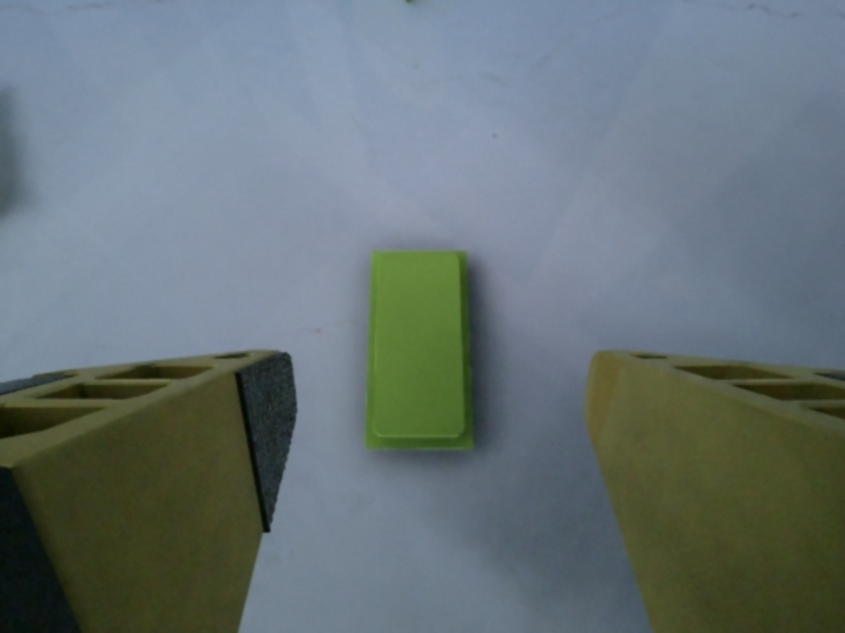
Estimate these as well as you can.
- Would you say the surface at (x=736, y=315) is left or right of the gripper? Return JSON.
- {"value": "right"}
- For the fingers to point straight at the green toy brick at (x=409, y=410), how much horizontal and vertical travel is needed in m? Round it. Return JSON. Count right and up as positive.
- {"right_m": -0.01, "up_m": -0.03}
- sideways offset the surface at (x=582, y=21) vs gripper
(in m) Round it. Return JSON. Positive means right.
- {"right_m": 0.07}
- Is the surface at (x=69, y=145) left or right of the gripper, and by how much in m? Round it. Return JSON. Positive means right.
- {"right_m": -0.14}
- If I'm looking through this camera, how far away is the green toy brick at (x=409, y=410) in m? Round it. Return JSON.
- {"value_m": 0.14}
- To line the tool tip up with the surface at (x=582, y=21), do you move up or down in the image? Return JSON.
- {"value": "up"}
- Is the surface at (x=69, y=145) still farther away than 0.069 m along the line the tool tip is pointing? Return JSON.
- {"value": true}
